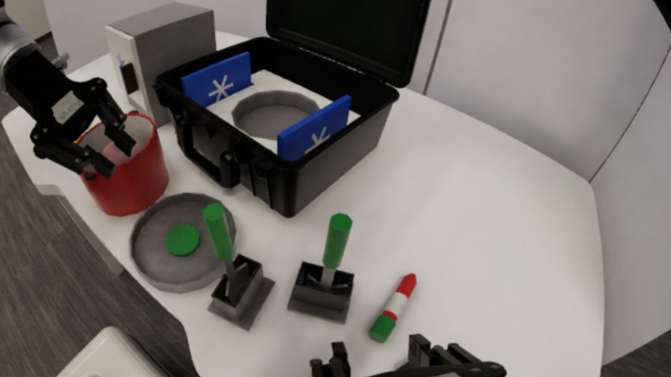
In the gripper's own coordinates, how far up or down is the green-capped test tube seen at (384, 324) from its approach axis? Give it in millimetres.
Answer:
Down: 13 millimetres.
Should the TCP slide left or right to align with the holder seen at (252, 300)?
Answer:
Left.
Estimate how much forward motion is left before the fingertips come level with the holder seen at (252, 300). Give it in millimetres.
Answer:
115 millimetres.
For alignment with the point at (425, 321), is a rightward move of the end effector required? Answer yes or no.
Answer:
Yes.
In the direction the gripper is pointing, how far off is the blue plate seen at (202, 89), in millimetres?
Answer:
228 millimetres.
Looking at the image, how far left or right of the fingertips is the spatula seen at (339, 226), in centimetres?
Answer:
Left: 2 centimetres.
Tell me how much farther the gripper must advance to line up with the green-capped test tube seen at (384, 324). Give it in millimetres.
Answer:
92 millimetres.
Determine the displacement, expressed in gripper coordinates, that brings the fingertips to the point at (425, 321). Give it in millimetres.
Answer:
Right: 80 millimetres, down: 20 millimetres, forward: 113 millimetres.
